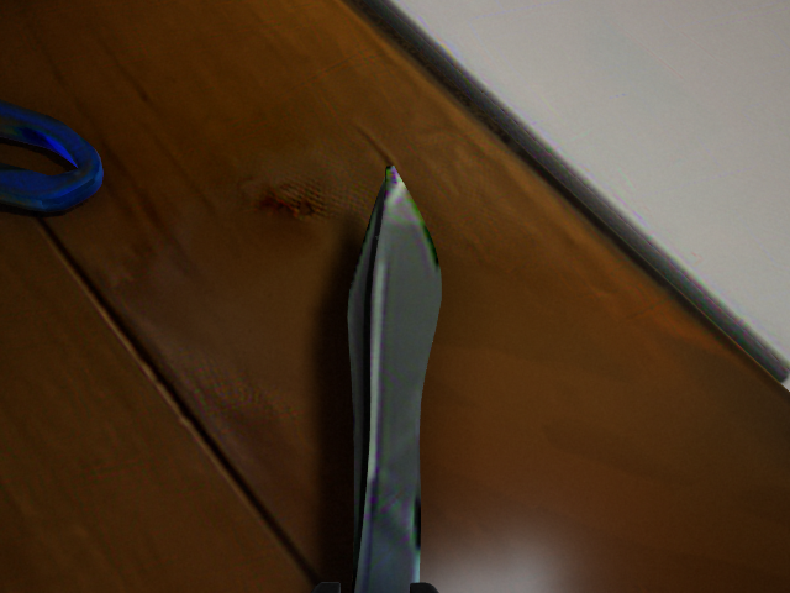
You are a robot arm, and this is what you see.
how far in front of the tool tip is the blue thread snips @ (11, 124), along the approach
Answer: 7.9 centimetres
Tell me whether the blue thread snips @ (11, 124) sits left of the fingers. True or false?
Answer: true
